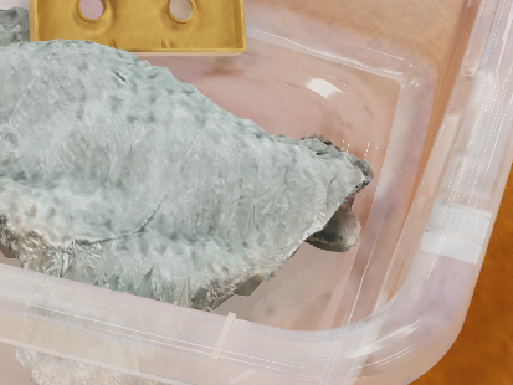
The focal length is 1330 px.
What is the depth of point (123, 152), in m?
0.456
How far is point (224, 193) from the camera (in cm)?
45.5
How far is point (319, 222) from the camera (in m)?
0.463
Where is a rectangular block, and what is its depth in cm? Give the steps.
Location: (142, 14)
Edge pixels: (27, 2), (243, 8)
Span in pixels = √((243 − 27)² + (8 − 2)²) = 216 px
Actual span ≈ 9.0 cm
Distance = focal length × actual span / span in pixels = 1330 × 9.0 / 216 = 55.4 cm
